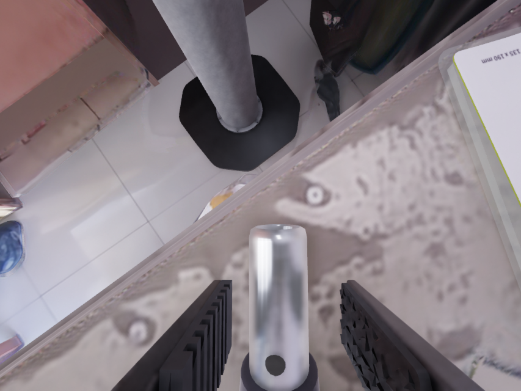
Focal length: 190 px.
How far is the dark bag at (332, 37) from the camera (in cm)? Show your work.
Physical span ≈ 29.9 cm
Edge pixels: (310, 9), (348, 58)
Span in pixels = √((348 − 310)² + (58 − 9)²) = 62 px
Depth = focal length × physical span / span in pixels = 190 × 29.9 / 62 = 91.6 cm
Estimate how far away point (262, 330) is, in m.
0.06
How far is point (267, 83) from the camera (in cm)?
88.7
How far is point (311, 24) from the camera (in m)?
0.89
